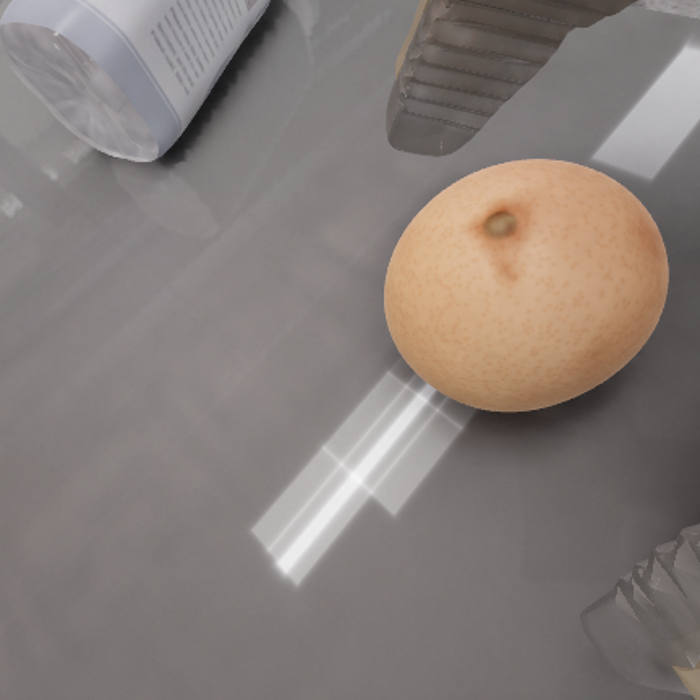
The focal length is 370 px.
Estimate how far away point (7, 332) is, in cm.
15.8
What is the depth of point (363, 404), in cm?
11.6
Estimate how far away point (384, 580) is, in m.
0.096
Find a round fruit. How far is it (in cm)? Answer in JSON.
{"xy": [482, 323], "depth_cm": 6.7}
